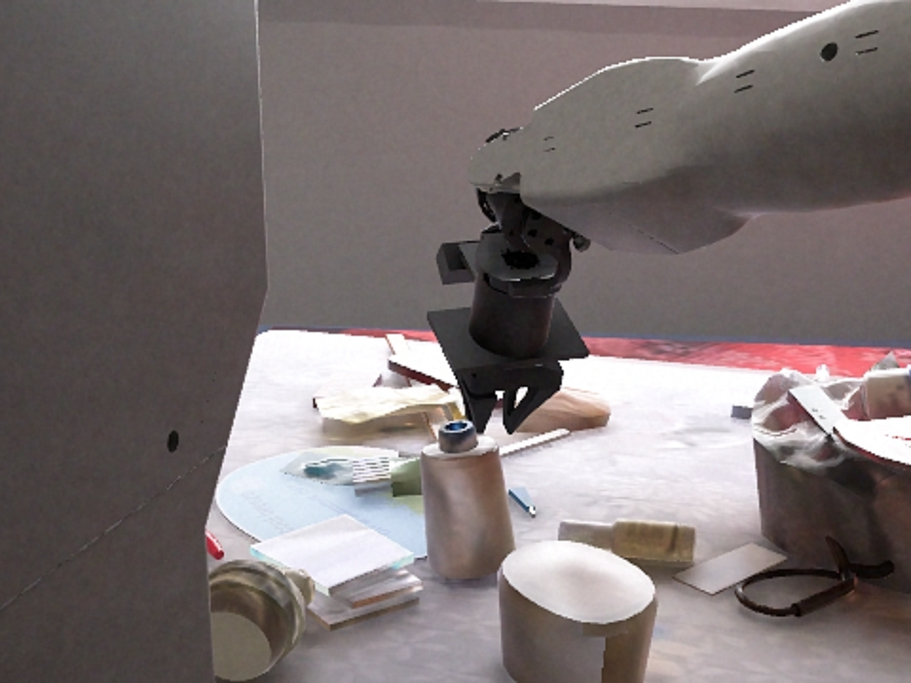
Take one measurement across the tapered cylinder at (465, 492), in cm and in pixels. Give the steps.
Actual size ~ 10.6 cm
Opposite edges: (458, 421), (474, 578)
Apparent size = sqrt((474 - 458)**2 + (578 - 421)**2) = 158 px
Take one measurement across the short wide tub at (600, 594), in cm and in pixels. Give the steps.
Actual size ~ 9.4 cm
Opposite edges: (499, 611), (656, 611)
Apparent size = 656 - 499 = 157 px
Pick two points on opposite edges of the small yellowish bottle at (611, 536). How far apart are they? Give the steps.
Actual size ~ 9.9 cm
Opposite edges: (558, 532), (696, 543)
Apparent size = sqrt((696 - 558)**2 + (543 - 532)**2) = 138 px
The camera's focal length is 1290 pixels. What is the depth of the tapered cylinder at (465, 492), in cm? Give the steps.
Depth = focal length * actual size / apparent size = 1290 * 10.6 / 158 = 86.5 cm
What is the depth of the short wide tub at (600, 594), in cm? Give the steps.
Depth = focal length * actual size / apparent size = 1290 * 9.4 / 157 = 77.2 cm
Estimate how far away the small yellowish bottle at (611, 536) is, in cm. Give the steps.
Depth = focal length * actual size / apparent size = 1290 * 9.9 / 138 = 92.5 cm
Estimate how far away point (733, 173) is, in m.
0.692
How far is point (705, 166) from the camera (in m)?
0.702
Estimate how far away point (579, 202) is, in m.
0.750
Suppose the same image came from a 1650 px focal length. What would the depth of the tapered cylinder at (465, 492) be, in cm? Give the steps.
Depth = focal length * actual size / apparent size = 1650 * 10.6 / 158 = 110.7 cm
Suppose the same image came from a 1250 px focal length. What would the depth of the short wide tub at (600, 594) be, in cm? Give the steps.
Depth = focal length * actual size / apparent size = 1250 * 9.4 / 157 = 74.8 cm
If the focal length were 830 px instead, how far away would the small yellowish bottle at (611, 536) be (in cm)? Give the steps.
Depth = focal length * actual size / apparent size = 830 * 9.9 / 138 = 59.5 cm
